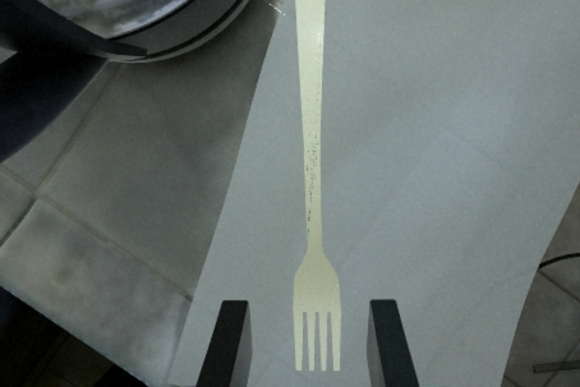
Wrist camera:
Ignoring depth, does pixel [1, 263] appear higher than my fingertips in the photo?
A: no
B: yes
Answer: B
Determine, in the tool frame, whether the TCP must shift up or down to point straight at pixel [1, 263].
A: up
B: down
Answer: B
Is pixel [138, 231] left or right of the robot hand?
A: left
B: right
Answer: A
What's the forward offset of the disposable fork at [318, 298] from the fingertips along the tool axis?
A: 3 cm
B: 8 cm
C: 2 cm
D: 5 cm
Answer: B
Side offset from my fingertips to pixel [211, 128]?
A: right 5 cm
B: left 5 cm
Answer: B
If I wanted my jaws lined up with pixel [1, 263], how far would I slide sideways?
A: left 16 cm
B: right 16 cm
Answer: A
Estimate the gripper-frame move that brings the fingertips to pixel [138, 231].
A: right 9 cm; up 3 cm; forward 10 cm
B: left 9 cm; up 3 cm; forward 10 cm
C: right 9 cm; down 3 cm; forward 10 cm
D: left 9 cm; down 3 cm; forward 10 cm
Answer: D
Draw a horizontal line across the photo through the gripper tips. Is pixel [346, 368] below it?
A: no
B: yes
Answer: B
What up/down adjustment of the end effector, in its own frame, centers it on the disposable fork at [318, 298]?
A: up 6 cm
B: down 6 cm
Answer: B
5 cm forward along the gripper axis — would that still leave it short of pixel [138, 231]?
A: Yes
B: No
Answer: A
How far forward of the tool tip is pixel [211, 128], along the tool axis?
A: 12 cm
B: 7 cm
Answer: A
